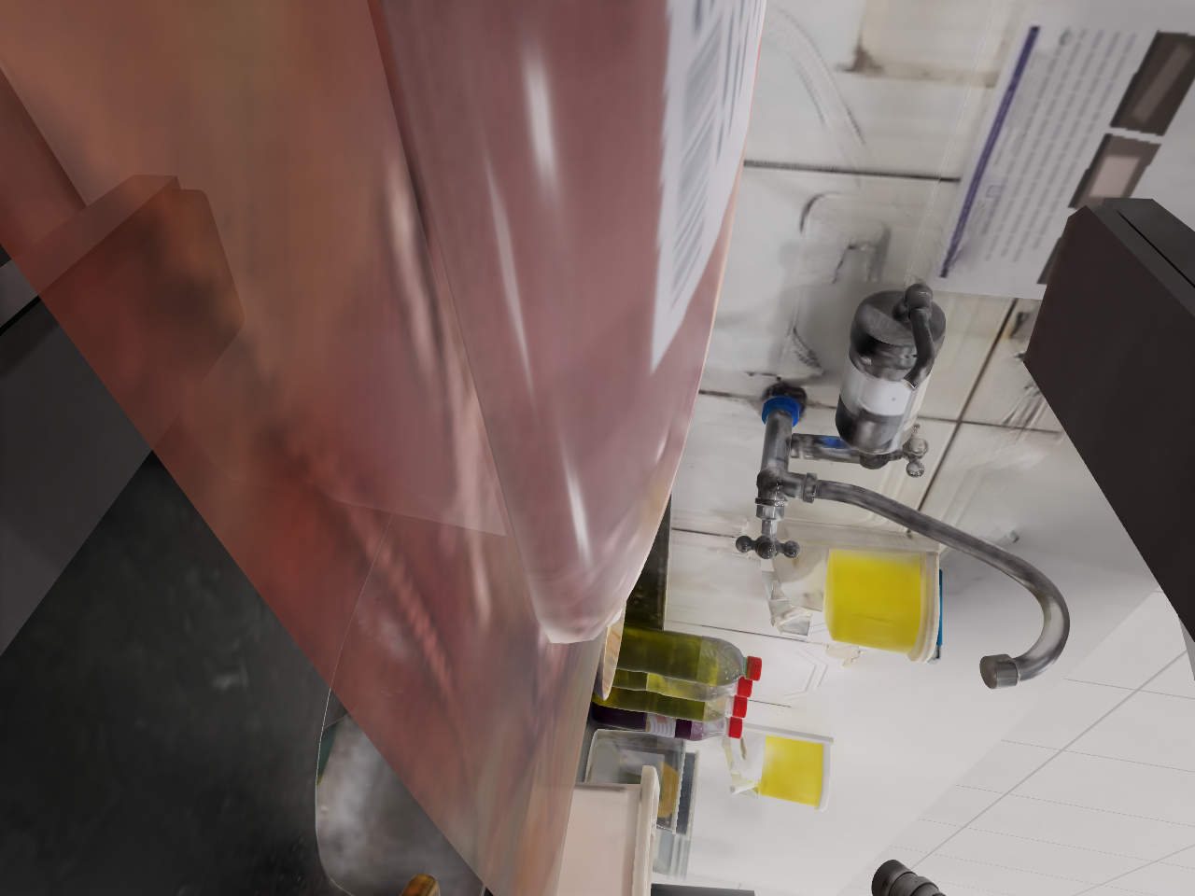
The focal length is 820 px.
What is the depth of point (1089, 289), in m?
0.069
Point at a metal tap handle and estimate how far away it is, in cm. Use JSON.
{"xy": [744, 543], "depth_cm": 70.6}
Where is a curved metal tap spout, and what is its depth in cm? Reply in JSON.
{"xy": [1054, 615], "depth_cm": 58.7}
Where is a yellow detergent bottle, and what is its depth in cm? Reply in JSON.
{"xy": [719, 659], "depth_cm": 105.6}
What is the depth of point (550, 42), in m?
0.063
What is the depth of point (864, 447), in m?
0.670
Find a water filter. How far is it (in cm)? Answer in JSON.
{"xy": [894, 373], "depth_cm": 60.3}
